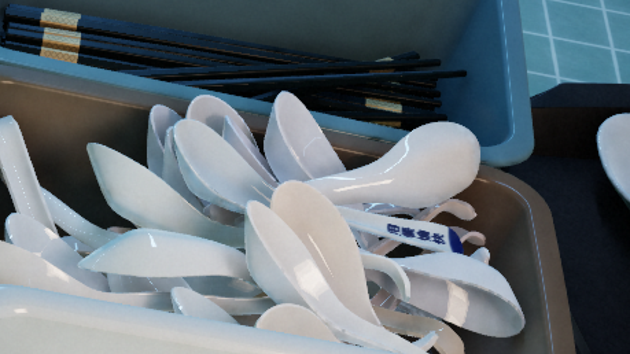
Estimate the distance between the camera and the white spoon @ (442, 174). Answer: It's roughly 1.36 metres from the lens.
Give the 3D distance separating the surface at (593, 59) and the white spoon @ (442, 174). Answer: My estimate is 0.37 metres.
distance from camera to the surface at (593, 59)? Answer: Around 1.71 metres.
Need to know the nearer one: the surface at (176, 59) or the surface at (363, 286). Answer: Looks like the surface at (363, 286).
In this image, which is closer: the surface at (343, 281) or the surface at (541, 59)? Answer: The surface at (343, 281), I think.
